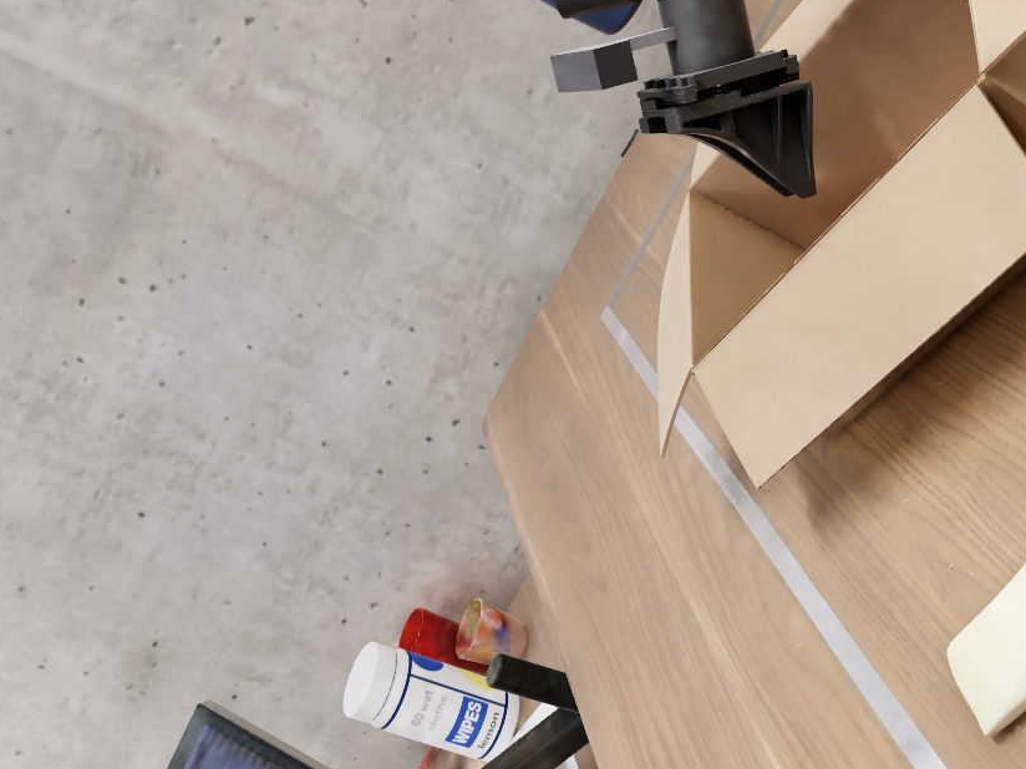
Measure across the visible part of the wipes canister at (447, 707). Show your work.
True span ≈ 22.8 cm
Edge pixels: (350, 675), (515, 730)
Apparent span = √((515 − 350)² + (730 − 675)²) = 174 px
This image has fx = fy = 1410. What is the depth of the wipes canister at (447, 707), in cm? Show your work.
Distance = focal length × true span / apparent span = 1410 × 22.8 / 174 = 184.8 cm
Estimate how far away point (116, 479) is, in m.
1.841
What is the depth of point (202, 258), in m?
1.739
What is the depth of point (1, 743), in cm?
197.5
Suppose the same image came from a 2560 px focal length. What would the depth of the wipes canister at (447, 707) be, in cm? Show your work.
Distance = focal length × true span / apparent span = 2560 × 22.8 / 174 = 335.4 cm
